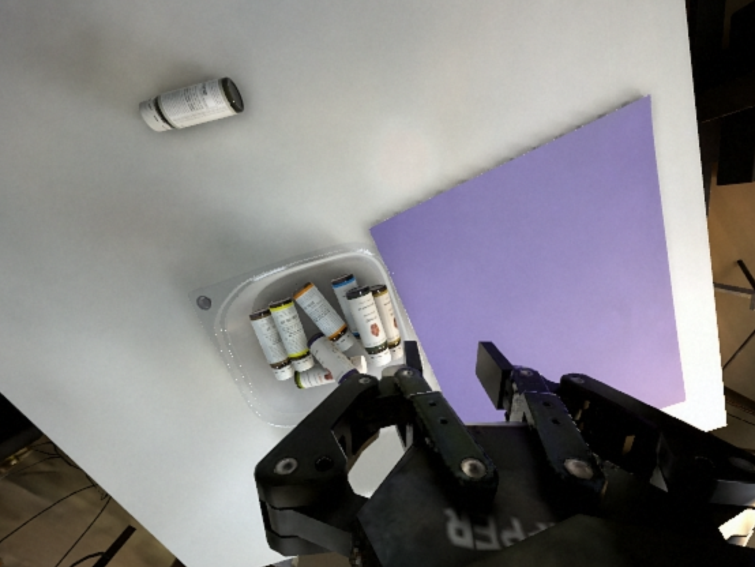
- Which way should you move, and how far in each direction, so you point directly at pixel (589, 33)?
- Right by 0.125 meters, then up by 0.217 meters.
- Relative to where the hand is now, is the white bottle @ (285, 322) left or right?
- Left.
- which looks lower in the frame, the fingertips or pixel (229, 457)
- Pixel (229, 457).
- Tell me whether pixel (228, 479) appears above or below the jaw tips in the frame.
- Below.
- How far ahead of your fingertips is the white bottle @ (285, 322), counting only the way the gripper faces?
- 0.121 meters.
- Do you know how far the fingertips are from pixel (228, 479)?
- 0.399 meters.
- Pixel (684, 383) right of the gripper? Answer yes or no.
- Yes.
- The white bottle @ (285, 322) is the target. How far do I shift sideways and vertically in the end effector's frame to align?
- Left by 0.139 meters, then down by 0.020 meters.
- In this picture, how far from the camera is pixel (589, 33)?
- 0.230 meters.
